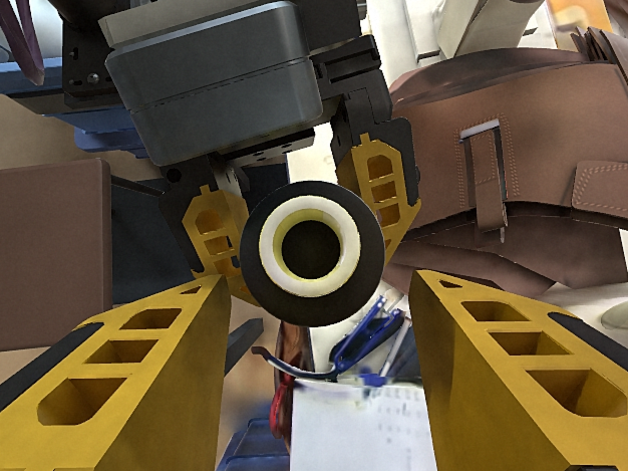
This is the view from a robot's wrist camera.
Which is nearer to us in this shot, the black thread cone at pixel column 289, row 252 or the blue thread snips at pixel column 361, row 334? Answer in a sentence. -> It looks like the black thread cone is nearer.
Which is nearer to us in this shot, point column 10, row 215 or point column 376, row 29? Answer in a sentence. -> It looks like point column 376, row 29 is nearer.
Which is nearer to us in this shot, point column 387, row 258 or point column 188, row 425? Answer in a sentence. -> It looks like point column 188, row 425 is nearer.
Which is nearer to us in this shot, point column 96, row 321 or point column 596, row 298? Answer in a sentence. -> It looks like point column 96, row 321 is nearer.
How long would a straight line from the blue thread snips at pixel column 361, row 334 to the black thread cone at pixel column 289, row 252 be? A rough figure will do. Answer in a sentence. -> I'd say 0.25 metres.
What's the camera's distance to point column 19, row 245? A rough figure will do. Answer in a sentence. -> I'd estimate 0.59 metres.
